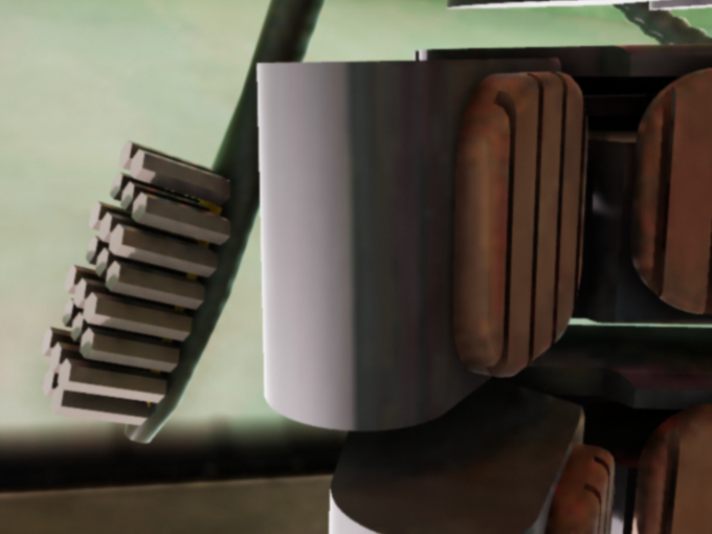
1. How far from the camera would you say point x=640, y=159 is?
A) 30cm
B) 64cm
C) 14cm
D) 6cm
D
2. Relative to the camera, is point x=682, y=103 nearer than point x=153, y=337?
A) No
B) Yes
B
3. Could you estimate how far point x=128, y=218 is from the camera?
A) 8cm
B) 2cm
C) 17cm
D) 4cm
A
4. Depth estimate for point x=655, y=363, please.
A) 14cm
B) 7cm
B
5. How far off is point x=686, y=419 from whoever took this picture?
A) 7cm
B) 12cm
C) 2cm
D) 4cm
A
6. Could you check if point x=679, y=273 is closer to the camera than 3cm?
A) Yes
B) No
B
